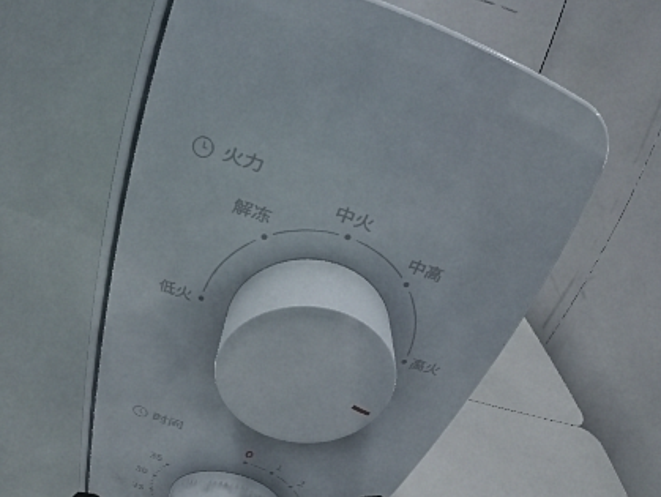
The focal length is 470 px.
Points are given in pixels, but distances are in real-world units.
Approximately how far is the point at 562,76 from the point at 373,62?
2.907 feet

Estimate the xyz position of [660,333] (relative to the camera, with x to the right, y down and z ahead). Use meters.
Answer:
(0.372, 0.091, 0.431)

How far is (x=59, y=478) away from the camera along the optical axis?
0.13 m

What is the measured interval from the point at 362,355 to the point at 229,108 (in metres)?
0.05

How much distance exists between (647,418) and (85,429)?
1.714 ft

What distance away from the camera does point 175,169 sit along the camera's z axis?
8.8cm

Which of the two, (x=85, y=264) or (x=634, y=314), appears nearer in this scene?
(x=85, y=264)

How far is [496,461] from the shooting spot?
36.9cm

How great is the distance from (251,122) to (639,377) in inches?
21.13

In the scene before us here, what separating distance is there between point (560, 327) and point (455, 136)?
2.039 feet

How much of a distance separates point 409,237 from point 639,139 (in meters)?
0.63

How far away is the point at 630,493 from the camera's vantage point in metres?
0.38

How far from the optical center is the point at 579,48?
0.74 metres

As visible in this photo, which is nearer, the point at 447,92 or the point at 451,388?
the point at 447,92

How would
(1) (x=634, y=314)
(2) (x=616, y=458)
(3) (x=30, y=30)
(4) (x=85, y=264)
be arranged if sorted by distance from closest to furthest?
(3) (x=30, y=30), (4) (x=85, y=264), (2) (x=616, y=458), (1) (x=634, y=314)

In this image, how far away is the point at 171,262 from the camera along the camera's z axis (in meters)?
0.10

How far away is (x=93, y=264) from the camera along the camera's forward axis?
97 millimetres

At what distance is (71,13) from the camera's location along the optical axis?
0.07 meters

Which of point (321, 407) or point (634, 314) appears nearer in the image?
point (321, 407)

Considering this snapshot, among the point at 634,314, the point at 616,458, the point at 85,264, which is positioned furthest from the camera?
the point at 634,314

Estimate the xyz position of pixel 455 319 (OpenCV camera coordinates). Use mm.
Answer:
(29, 16, 104)

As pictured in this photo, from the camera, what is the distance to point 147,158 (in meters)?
0.09

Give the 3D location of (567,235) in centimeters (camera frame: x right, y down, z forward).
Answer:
(5.3, -0.3, 9.6)
